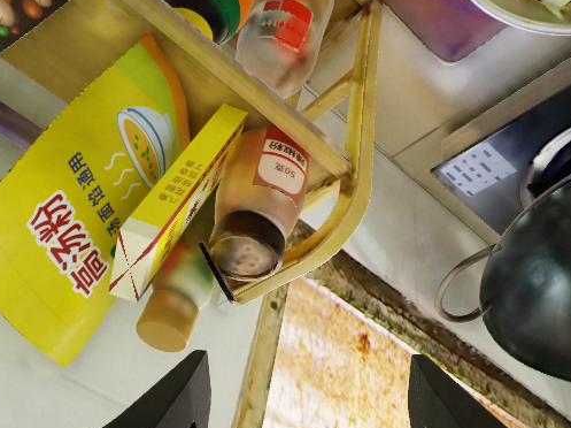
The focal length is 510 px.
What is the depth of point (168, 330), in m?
0.299
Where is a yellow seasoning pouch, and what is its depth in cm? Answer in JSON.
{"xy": [83, 196], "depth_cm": 29.1}
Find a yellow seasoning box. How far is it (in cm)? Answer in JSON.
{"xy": [139, 247], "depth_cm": 28.1}
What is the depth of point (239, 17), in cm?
44.8
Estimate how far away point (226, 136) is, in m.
0.340
